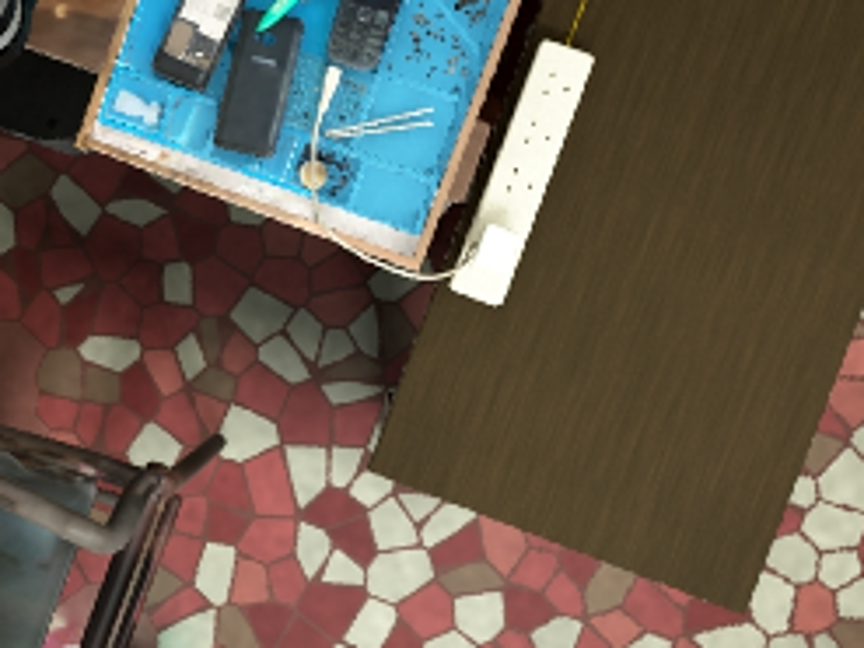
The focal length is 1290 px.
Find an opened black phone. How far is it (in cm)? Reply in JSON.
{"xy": [201, 19], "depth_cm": 110.6}
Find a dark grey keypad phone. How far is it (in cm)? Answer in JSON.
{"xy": [369, 12], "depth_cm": 108.4}
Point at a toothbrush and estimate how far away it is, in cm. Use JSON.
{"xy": [285, 5], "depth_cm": 109.2}
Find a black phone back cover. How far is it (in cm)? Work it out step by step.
Pixel: (260, 117)
Edges: (242, 153), (273, 21)
Size in the image = sqrt((273 - 242)^2 + (153 - 21)^2) = 136 px
True size ≈ 11.6 cm
Depth = focal length * true size / size in the image = 1290 * 11.6 / 136 = 110.0 cm
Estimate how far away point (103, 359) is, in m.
1.896
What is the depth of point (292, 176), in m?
1.103
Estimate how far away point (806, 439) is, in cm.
126.1
